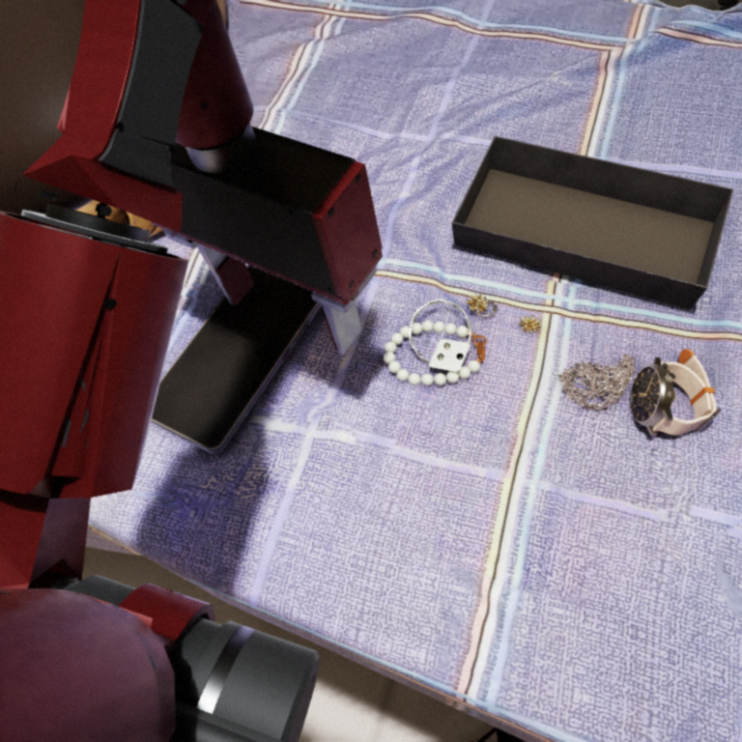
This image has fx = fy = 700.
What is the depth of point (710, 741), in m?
0.403
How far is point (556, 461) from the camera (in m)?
0.497
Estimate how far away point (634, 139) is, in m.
0.640
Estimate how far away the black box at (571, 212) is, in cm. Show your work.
True size ≈ 20.8 cm
Opposite edges: (470, 185), (717, 251)
Size in the image = √((717 - 470)² + (251 - 185)²) = 256 px
Depth = focal length · true size / size in the image = 700 · 20.8 / 256 = 56.9 cm
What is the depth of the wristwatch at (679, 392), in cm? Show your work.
True size ≈ 5.8 cm
Opposite edges: (633, 415), (708, 379)
Size in the image = √((708 - 633)² + (415 - 379)²) = 83 px
Depth = focal length · true size / size in the image = 700 · 5.8 / 83 = 48.9 cm
